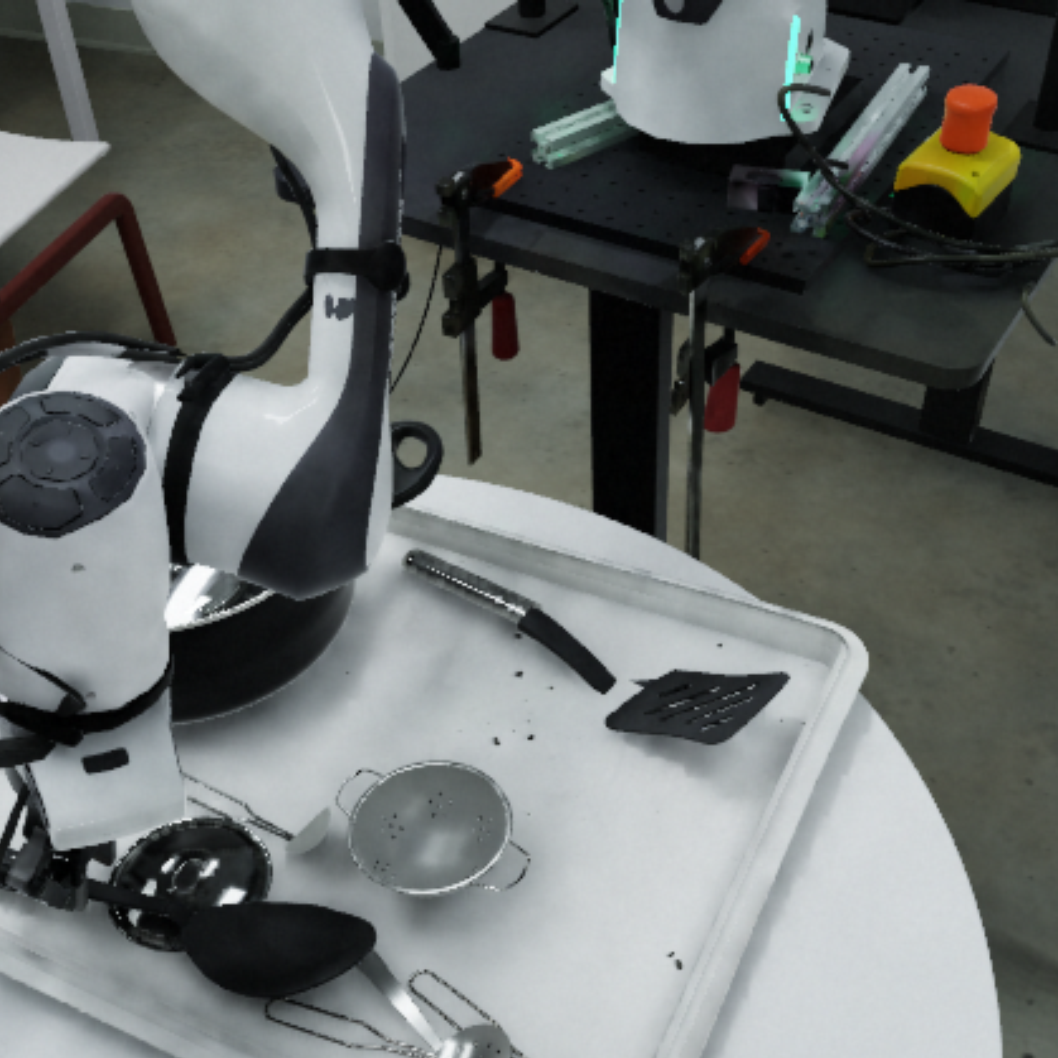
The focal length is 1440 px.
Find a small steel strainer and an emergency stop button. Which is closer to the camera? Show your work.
Small steel strainer: pixel (433, 847), depth: about 88.2 cm
Emergency stop button: pixel (980, 107), depth: about 103.4 cm
Comparison: 88.2 < 103.4
Closer: small steel strainer
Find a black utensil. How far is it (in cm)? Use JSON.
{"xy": [256, 953], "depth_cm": 83.4}
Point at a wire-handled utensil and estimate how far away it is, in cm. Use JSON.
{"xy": [478, 1031], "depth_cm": 78.4}
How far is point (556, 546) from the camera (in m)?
1.051
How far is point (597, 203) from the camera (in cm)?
111.9
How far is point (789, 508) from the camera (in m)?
2.212
